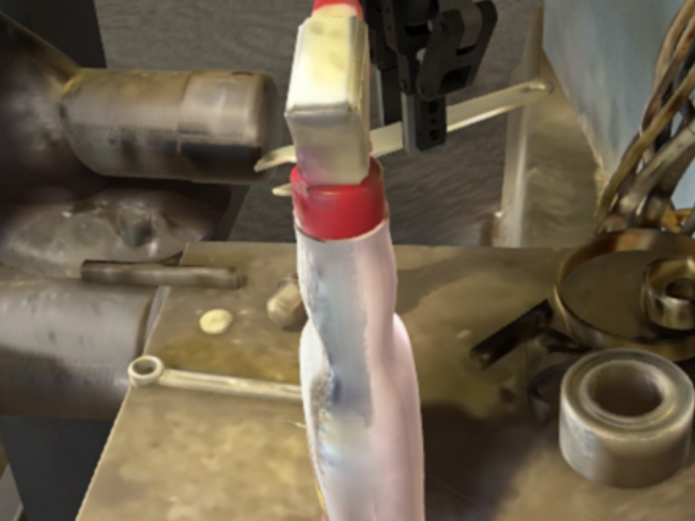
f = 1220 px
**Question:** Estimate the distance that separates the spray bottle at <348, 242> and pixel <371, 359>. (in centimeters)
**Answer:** 4.8 centimetres

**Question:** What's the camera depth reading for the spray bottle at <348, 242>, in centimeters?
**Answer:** 43.7 centimetres

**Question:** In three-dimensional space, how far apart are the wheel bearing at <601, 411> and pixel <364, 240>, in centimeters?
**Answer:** 19.3 centimetres

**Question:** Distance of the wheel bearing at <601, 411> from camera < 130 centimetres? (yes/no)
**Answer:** Yes

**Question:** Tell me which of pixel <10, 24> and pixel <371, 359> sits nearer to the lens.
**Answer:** Pixel <371, 359>

